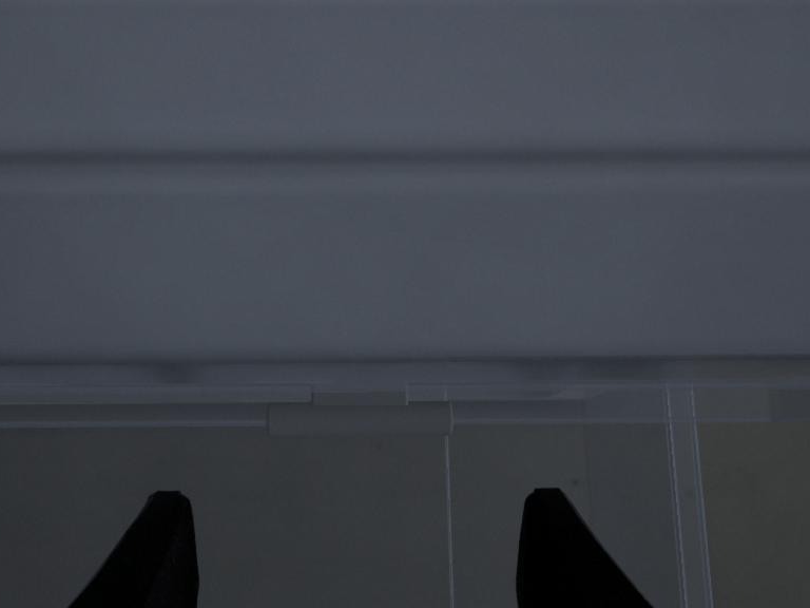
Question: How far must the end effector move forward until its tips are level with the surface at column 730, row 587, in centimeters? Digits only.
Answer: 11.7

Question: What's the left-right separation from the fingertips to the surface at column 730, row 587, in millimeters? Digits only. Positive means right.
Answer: +132

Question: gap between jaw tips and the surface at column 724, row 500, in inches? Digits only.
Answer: 8.7

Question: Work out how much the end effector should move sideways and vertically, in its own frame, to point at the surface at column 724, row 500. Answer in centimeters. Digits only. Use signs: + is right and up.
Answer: (+13.2, -11.3)

